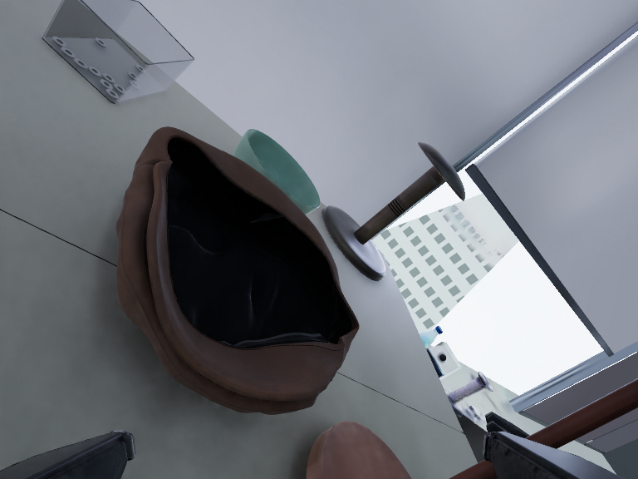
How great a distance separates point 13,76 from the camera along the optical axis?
0.323 metres

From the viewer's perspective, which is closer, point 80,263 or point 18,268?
point 18,268

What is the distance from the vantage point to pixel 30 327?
210 mm

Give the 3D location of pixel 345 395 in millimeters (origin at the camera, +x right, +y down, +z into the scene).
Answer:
(27, 156, 402)

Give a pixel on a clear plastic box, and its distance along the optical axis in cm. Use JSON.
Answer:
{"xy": [121, 45], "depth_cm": 38.2}

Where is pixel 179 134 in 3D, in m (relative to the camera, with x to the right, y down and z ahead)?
(-0.095, -0.072, 0.274)

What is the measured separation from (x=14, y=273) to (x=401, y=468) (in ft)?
1.049

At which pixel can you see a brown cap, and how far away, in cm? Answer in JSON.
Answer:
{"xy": [184, 239], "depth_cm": 31.4}

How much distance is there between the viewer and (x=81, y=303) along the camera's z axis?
24.1 cm

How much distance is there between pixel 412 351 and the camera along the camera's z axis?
63.0 centimetres

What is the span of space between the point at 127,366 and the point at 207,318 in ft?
0.261

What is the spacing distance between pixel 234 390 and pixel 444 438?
42.0 cm

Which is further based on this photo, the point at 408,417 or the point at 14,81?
the point at 408,417

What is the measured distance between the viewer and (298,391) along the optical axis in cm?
22.0

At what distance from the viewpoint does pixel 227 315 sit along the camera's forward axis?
0.321 m

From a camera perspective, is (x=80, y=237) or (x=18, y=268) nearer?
(x=18, y=268)

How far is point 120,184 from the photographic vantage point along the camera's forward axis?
0.340 meters

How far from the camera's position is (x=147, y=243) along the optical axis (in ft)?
0.629

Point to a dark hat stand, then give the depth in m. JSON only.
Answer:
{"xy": [346, 240], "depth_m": 0.679}

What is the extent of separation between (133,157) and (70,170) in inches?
3.17
